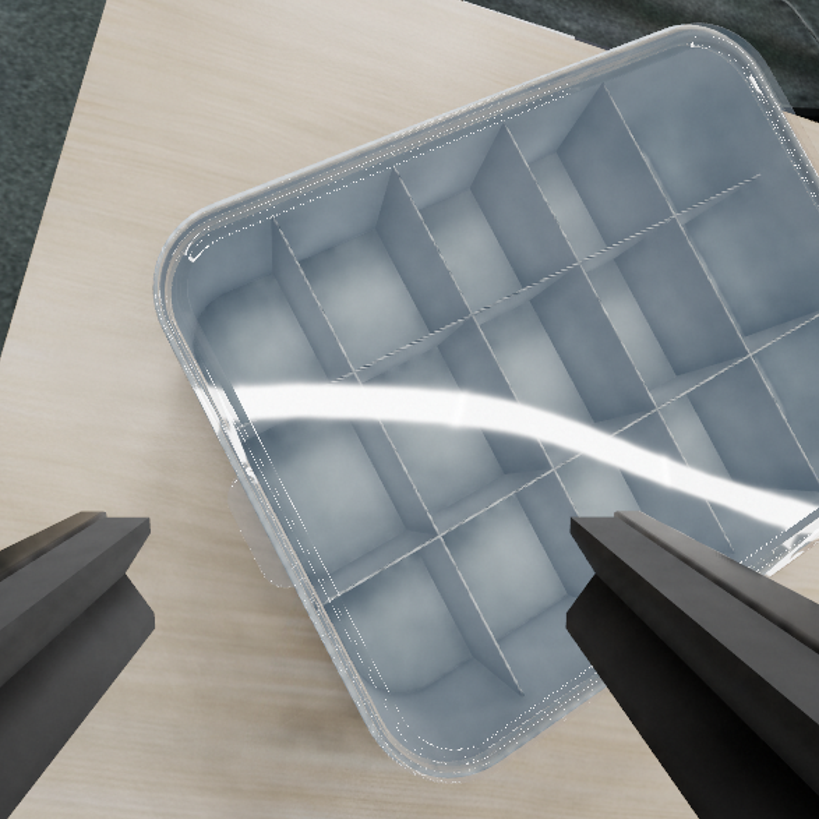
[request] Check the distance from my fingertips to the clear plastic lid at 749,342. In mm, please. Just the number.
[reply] 242
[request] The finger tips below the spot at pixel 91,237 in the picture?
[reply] yes
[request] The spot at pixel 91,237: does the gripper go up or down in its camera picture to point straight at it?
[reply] up
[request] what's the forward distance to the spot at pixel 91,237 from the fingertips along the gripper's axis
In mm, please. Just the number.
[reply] 203
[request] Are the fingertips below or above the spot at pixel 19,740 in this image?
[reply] above
